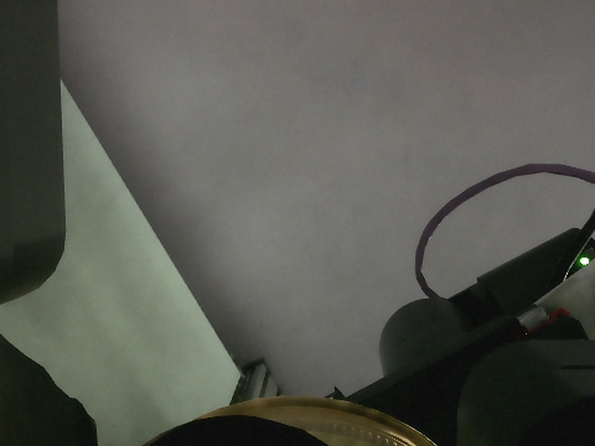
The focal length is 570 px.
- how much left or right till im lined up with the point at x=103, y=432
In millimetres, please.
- 152 mm left.
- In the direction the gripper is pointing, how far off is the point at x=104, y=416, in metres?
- Roughly 0.27 m.
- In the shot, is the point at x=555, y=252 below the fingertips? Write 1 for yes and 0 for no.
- 0.
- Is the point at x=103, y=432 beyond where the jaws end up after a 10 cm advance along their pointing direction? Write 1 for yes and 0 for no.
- 1
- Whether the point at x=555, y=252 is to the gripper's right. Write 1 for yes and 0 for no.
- 1
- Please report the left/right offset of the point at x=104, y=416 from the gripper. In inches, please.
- 6 in left.
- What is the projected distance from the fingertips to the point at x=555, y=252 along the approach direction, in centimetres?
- Roughly 17 cm.
